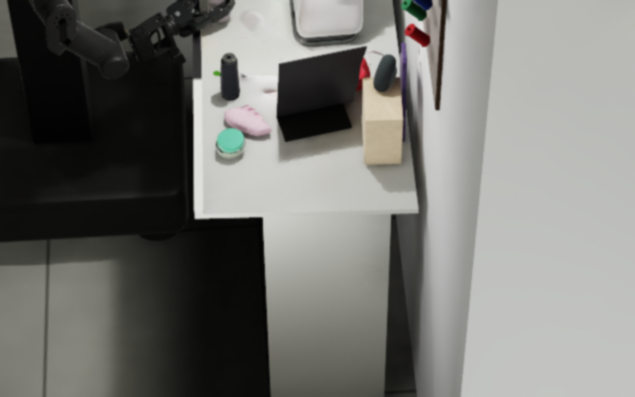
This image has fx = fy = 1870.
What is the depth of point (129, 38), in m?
4.645
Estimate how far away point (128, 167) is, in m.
5.130
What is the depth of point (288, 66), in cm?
434.9
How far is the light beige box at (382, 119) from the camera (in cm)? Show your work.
True size ≈ 17.5 cm
Opposite edges: (382, 92), (382, 163)
Size in the image = 163 - 92 = 71 px
Depth = focal length · true size / size in the image = 1870 · 17.5 / 71 = 460.9 cm
